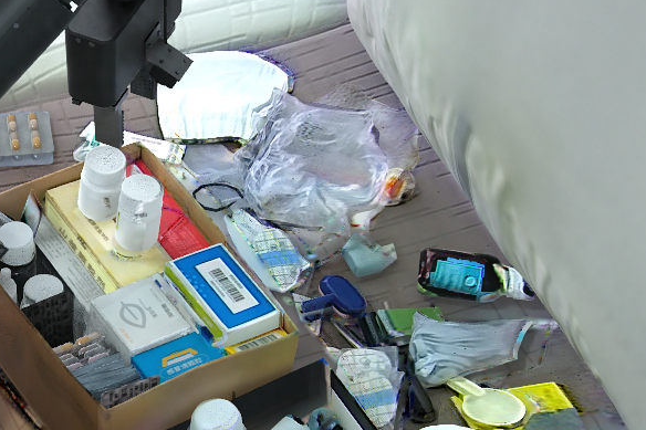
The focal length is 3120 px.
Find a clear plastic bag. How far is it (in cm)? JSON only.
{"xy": [306, 177], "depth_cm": 288.6}
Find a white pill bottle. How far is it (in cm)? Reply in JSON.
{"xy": [134, 237], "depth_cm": 272.5}
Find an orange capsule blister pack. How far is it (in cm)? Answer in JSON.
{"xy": [0, 135], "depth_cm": 295.5}
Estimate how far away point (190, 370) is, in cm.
262.2
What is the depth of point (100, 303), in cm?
268.9
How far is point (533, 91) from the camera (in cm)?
267.8
